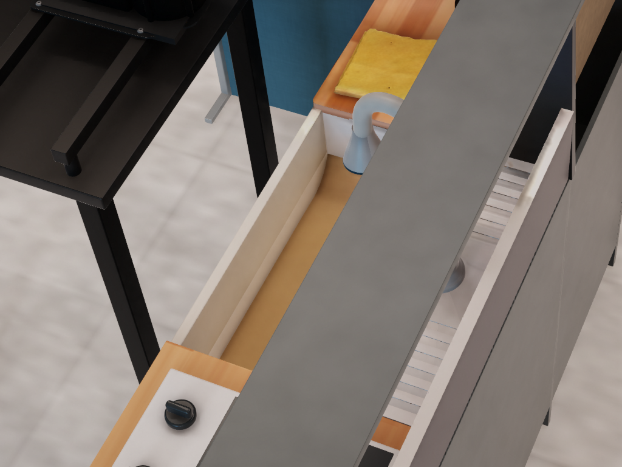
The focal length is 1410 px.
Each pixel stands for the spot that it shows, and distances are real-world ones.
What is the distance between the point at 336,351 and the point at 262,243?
1.628 feet

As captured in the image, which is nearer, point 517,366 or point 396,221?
point 396,221

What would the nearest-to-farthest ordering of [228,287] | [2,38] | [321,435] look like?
[321,435] → [228,287] → [2,38]

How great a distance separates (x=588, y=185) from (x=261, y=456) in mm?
753

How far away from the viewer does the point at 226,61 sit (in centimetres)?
228.2

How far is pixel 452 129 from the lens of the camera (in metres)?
1.178

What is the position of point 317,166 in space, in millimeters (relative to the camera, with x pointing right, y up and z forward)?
(7, 78, 1630)

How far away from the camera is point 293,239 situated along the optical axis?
5.284 ft

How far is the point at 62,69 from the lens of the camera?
169.4 centimetres

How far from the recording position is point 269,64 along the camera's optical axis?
2238 millimetres

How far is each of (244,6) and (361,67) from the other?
261 millimetres

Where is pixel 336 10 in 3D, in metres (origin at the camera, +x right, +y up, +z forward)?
(0.038, 0.328, 2.073)

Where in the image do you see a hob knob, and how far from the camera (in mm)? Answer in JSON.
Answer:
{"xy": [176, 411], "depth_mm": 1326}

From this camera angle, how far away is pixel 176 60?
168.6 centimetres

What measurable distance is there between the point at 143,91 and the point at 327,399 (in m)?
0.724

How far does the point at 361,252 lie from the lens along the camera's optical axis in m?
1.108

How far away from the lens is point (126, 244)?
66.29 inches

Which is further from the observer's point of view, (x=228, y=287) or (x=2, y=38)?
(x=2, y=38)
